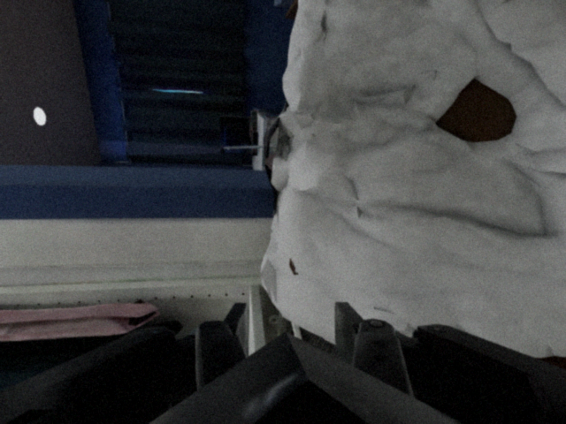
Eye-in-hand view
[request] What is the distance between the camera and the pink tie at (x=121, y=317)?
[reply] Relative to the camera, the pink tie at (x=121, y=317) sits at a depth of 18.0 in.
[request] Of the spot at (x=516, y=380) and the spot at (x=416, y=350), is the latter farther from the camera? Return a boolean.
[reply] true
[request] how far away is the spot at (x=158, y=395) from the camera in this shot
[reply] The scene depth at the spot at (x=158, y=395) is 3.6 in.
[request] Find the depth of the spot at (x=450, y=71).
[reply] In camera coordinates, the spot at (x=450, y=71) has a depth of 12.5 in.
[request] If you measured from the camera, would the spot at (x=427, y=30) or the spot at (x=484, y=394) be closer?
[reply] Of the spot at (x=484, y=394) and the spot at (x=427, y=30), the one nearer the lens is the spot at (x=484, y=394).
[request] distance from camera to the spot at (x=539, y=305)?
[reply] The spot at (x=539, y=305) has a depth from the camera of 10.9 in.
